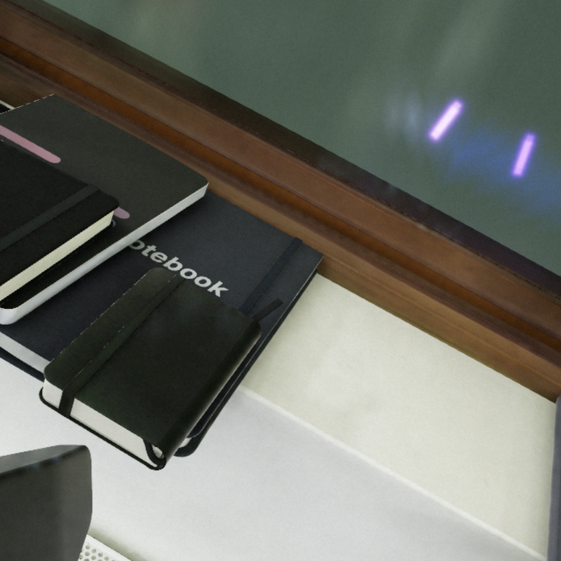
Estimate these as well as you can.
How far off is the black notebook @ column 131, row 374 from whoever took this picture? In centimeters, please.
34.9 cm.

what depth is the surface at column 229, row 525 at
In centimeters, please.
47.6 cm.

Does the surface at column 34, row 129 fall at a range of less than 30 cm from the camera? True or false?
False.

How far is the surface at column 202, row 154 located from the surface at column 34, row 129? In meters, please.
0.139 m.

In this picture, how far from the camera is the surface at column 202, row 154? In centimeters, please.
59.0 cm.

